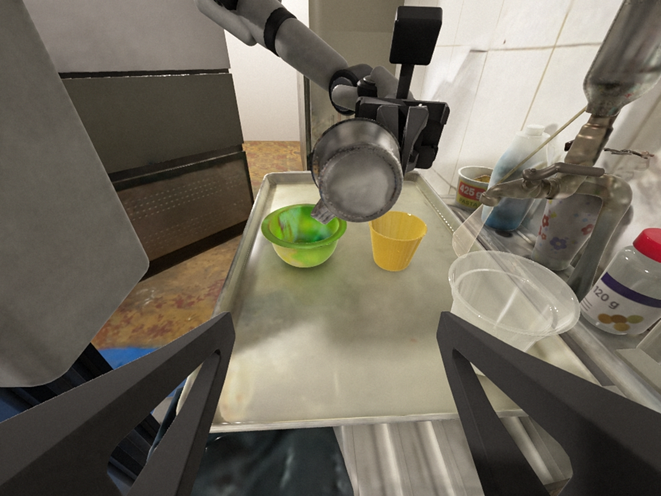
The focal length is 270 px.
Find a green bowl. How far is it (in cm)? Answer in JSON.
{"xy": [286, 220], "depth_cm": 48.9}
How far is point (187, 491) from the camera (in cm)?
8.1
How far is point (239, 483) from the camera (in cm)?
24.6
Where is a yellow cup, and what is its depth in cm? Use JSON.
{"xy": [397, 241], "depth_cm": 39.2}
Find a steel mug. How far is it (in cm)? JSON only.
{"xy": [346, 155], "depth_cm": 20.5}
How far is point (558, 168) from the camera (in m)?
0.324
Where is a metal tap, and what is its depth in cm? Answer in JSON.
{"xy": [609, 192], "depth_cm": 35.1}
